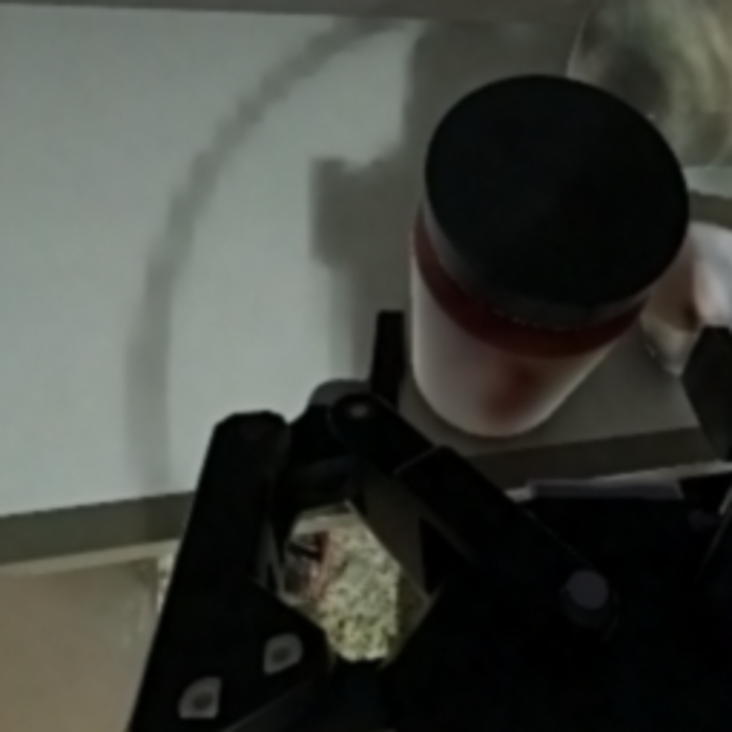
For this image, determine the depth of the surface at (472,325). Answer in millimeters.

132 mm

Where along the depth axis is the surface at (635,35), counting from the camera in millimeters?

235 mm

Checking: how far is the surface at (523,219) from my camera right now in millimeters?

116 mm

